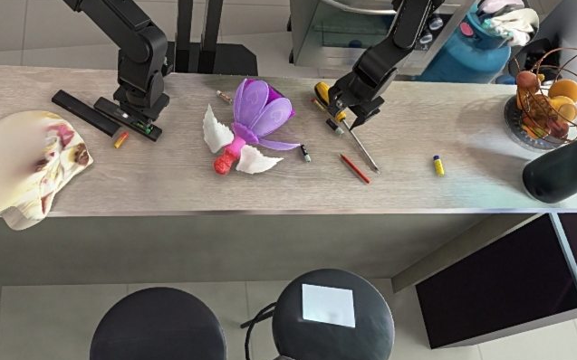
From where the picture was taken, the bar stool at pixel (x=317, y=345) is about 1.33 metres away.
The z-distance from the camera to pixel (x=569, y=159) is 1.22 metres.
The 3D distance between the bar stool at pixel (x=317, y=345) and the purple fairy toy at pixel (x=264, y=103) comes to 0.65 metres.
Pixel (x=437, y=39) appears at a camera distance of 2.34 metres.
Pixel (x=108, y=263) sits deeper in the scene than the dark container at pixel (x=547, y=172), by 0.47 metres.
Of the two, pixel (x=462, y=314) and the purple fairy toy at pixel (x=264, y=103), the one nearest the camera is the purple fairy toy at pixel (x=264, y=103).
The estimated distance from pixel (x=185, y=60) to the dark container at pixel (x=547, y=172) is 1.22 metres.
